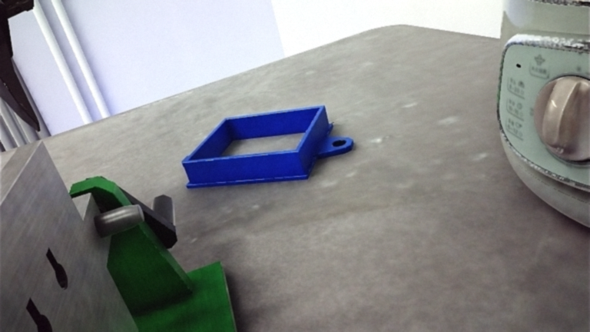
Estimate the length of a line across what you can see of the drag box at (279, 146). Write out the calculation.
Physical size ≈ 15.6 cm
Opposite edges: (183, 159), (349, 137)
Apparent size = sqrt((349 - 183)^2 + (159 - 137)^2) = 167 px
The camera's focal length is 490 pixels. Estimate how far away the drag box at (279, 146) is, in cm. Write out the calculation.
Depth = focal length * physical size / apparent size = 490 * 15.6 / 167 = 45.8 cm
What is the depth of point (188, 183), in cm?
46.3
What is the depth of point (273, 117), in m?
0.517
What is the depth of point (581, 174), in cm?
23.1
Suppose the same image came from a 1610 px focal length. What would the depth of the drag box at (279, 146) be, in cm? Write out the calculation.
Depth = focal length * physical size / apparent size = 1610 * 15.6 / 167 = 150.4 cm
